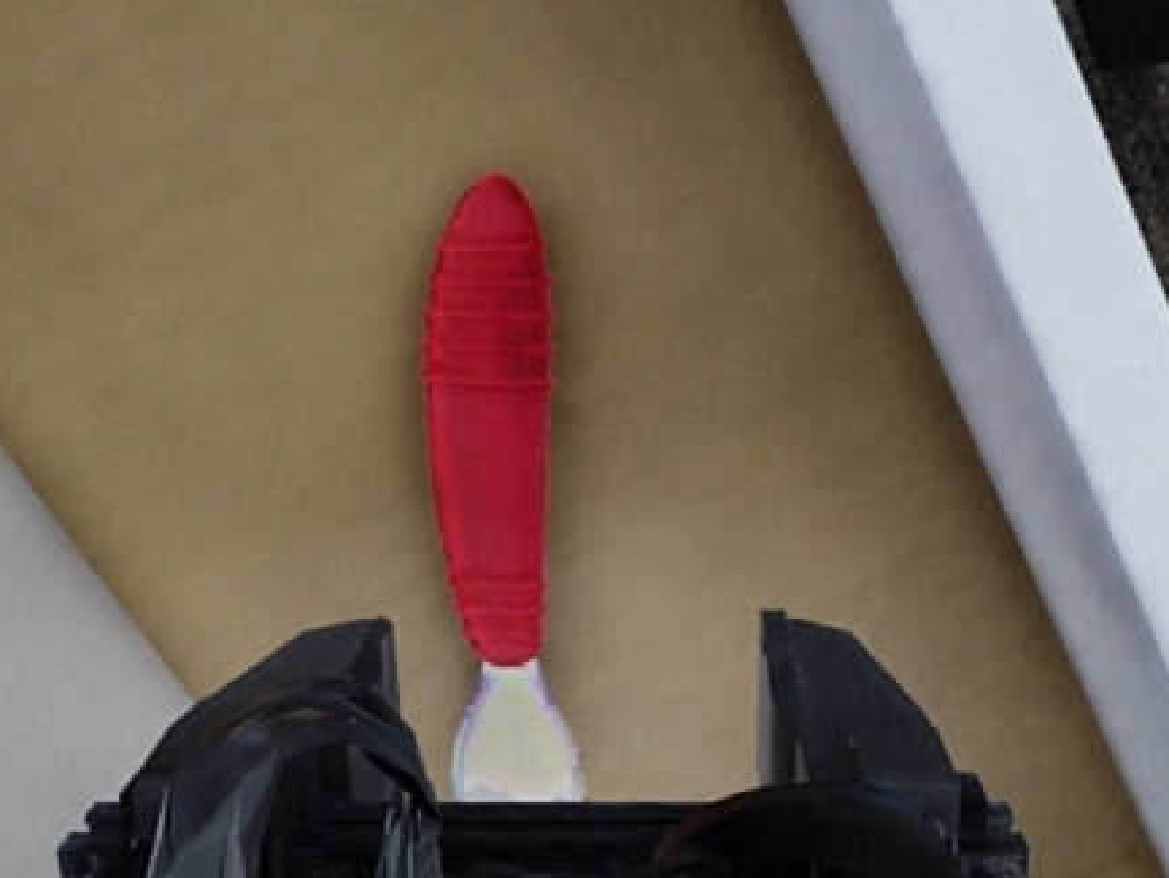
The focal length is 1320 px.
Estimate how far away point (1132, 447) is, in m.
0.135
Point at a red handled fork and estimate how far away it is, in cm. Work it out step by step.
Pixel: (487, 401)
Edges: (432, 495), (547, 487)
Apparent size = √((547 - 432)² + (495 - 487)²) = 115 px
Physical size ≈ 1.9 cm
Distance = focal length × physical size / apparent size = 1320 × 1.9 / 115 = 21.8 cm
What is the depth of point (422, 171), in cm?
20.7
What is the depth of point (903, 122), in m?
0.145
